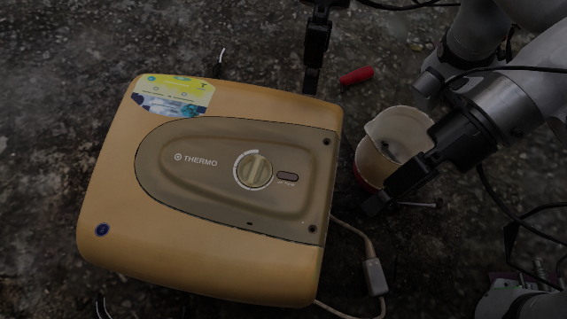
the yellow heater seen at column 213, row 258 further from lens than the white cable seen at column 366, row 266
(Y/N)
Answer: N
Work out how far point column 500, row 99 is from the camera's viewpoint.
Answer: Around 46.5 centimeters
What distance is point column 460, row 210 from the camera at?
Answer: Around 93.4 centimeters
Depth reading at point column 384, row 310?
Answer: Around 84.1 centimeters
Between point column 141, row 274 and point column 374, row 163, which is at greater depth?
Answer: Point column 374, row 163
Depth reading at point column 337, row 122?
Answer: Around 63.6 centimeters
